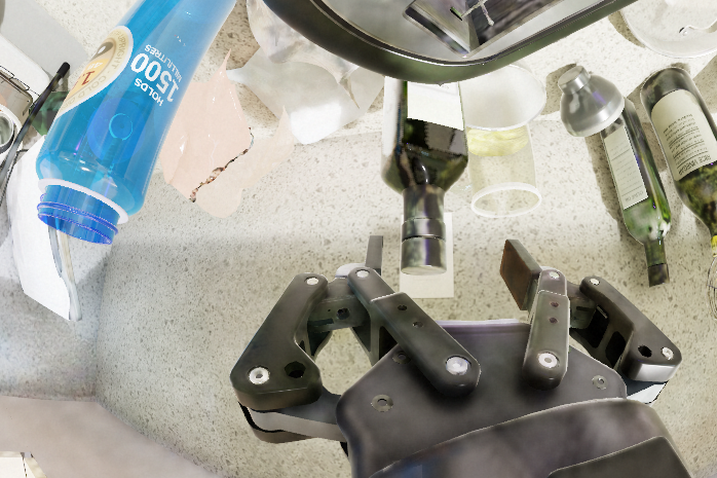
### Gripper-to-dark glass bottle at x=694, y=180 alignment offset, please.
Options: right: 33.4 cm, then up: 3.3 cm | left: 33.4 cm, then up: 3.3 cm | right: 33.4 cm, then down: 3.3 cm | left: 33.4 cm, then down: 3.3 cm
right: 33.4 cm, then up: 3.3 cm

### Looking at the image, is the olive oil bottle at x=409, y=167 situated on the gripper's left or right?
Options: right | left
left

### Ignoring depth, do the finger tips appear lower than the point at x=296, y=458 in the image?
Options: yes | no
no

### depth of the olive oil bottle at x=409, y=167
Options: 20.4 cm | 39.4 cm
20.4 cm

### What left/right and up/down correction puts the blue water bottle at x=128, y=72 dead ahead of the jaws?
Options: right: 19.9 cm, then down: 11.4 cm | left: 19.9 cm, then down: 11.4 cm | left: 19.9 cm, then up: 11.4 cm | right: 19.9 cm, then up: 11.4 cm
left: 19.9 cm, then up: 11.4 cm

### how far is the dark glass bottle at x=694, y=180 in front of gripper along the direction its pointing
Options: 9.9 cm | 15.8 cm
9.9 cm

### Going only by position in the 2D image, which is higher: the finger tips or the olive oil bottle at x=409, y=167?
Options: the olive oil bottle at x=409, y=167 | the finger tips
the olive oil bottle at x=409, y=167

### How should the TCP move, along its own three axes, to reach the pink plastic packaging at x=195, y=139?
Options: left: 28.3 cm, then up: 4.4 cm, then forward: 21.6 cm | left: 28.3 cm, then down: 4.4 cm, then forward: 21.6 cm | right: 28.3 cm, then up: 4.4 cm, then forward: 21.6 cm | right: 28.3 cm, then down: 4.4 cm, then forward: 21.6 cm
left: 28.3 cm, then up: 4.4 cm, then forward: 21.6 cm

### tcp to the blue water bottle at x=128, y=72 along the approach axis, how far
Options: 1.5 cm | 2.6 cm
1.5 cm

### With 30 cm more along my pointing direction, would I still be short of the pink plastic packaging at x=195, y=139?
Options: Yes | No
No

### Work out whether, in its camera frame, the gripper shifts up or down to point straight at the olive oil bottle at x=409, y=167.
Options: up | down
up

